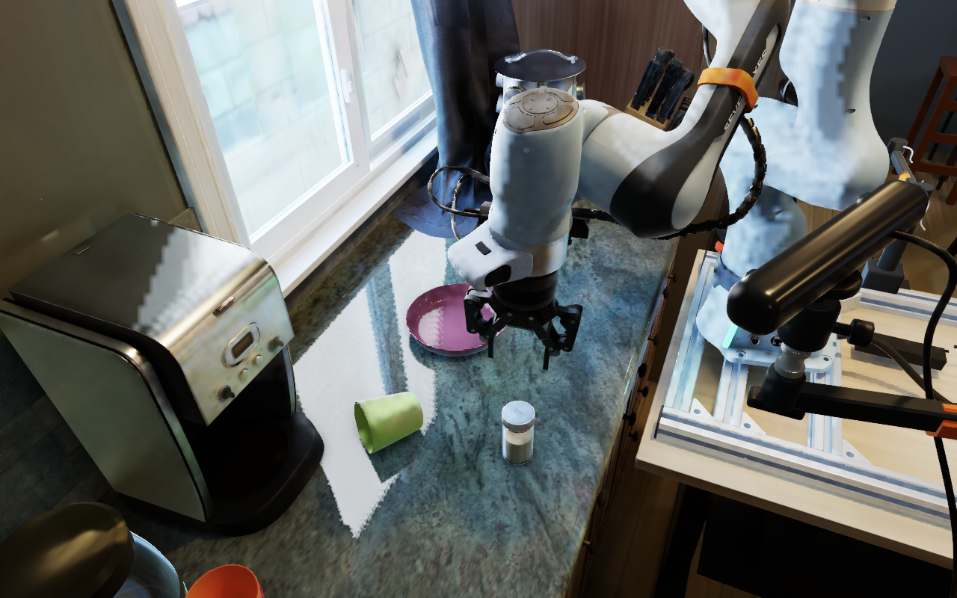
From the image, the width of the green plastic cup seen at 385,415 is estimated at 6.8 cm.
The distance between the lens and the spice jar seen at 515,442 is 83.6 cm.
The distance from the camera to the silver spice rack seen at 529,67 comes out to 117.1 cm.
